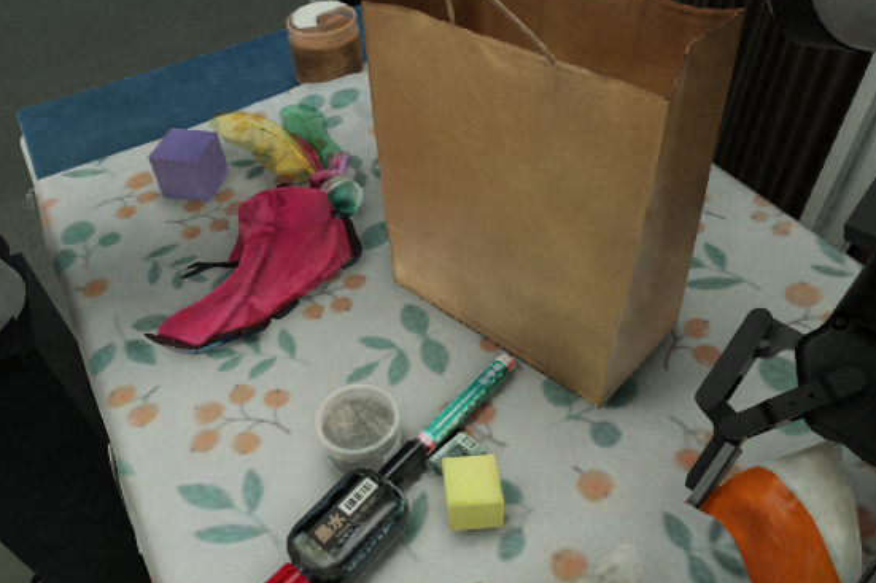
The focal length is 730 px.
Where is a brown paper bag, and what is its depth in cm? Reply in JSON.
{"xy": [555, 135], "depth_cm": 40.8}
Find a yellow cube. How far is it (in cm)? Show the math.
Pixel: (465, 505)
Edge pixels: (470, 455), (476, 528)
Size in pixels = √((476 − 470)² + (528 − 455)²) = 73 px
Actual size ≈ 4.7 cm
Depth = focal length × actual size ÷ size in pixels = 730 × 4.7 ÷ 73 = 47.0 cm
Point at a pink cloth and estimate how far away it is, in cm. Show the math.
Pixel: (310, 234)
Edge pixels: (154, 342), (332, 207)
Size in pixels = √((332 − 154)² + (342 − 207)²) = 223 px
Actual size ≈ 19.7 cm
Depth = focal length × actual size ÷ size in pixels = 730 × 19.7 ÷ 223 = 64.5 cm
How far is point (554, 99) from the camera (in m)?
0.396
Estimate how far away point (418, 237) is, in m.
0.564
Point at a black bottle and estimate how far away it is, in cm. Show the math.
Pixel: (356, 532)
Edge pixels: (303, 575), (394, 484)
Size in pixels = √((394 − 303)² + (575 − 484)²) = 129 px
Actual size ≈ 7.9 cm
Depth = focal length × actual size ÷ size in pixels = 730 × 7.9 ÷ 129 = 44.7 cm
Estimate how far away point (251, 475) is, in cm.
52.0
